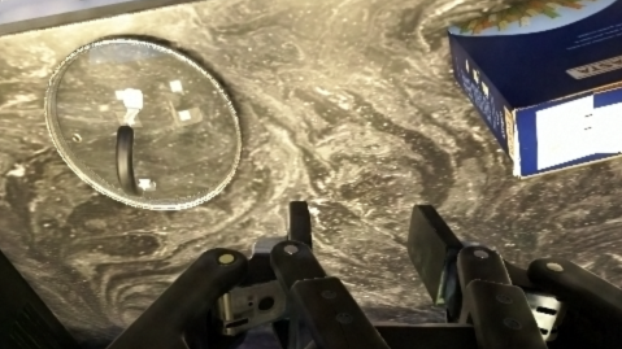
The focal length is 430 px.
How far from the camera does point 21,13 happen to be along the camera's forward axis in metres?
0.419

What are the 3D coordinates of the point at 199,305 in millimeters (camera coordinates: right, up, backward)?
(-26, -31, -98)

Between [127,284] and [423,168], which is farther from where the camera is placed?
[127,284]

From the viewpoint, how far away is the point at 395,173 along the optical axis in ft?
1.332

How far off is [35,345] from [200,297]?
52.2 centimetres

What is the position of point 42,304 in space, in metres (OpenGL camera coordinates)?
(-0.336, -0.162, -0.505)

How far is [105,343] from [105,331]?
30 millimetres

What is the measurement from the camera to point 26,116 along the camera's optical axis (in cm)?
36.1

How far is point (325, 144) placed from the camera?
38.6 cm

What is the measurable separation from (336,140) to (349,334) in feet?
1.004

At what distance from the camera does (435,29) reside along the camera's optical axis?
1.077 feet

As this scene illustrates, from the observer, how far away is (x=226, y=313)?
115 millimetres

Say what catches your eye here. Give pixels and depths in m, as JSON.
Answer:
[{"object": "glass pot lid", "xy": [143, 132], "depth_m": 0.341}, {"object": "blue cardboard box", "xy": [573, 62], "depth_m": 0.246}]

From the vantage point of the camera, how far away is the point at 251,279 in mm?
119

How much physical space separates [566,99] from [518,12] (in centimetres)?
11.4

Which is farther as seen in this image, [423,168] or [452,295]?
[423,168]

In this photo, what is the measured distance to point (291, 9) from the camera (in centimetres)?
31.7

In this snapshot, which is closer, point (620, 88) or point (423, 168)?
point (620, 88)
